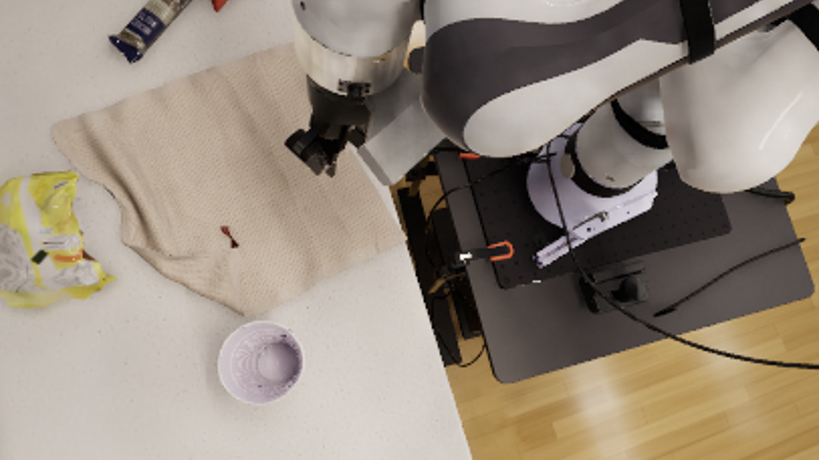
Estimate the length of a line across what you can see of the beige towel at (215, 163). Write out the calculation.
Physical size ~ 35.1 cm
Endpoints: (168, 82), (294, 298)
Size in the image = sqrt((294 - 168)**2 + (298 - 82)**2) = 250 px
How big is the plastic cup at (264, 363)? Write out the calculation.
Physical size ~ 9.5 cm
Endpoints: (218, 363), (304, 363)
Size in the image = 304 - 218 = 86 px
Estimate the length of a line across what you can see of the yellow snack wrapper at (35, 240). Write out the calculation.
Physical size ~ 15.1 cm
Endpoints: (13, 177), (57, 300)
Size in the image = sqrt((57 - 13)**2 + (300 - 177)**2) = 131 px
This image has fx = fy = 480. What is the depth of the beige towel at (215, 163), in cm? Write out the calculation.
Distance from the camera = focal length * physical size / size in the image = 480 * 35.1 / 250 = 67.4 cm
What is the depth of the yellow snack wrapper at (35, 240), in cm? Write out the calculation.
Distance from the camera = focal length * physical size / size in the image = 480 * 15.1 / 131 = 55.3 cm
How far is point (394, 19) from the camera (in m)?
0.314
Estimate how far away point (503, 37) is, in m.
0.240
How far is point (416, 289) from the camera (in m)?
0.686
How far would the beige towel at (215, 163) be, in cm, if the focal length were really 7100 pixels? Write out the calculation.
Distance from the camera = focal length * physical size / size in the image = 7100 * 35.1 / 250 = 996.8 cm
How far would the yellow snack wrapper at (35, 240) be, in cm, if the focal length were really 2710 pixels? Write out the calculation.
Distance from the camera = focal length * physical size / size in the image = 2710 * 15.1 / 131 = 312.4 cm
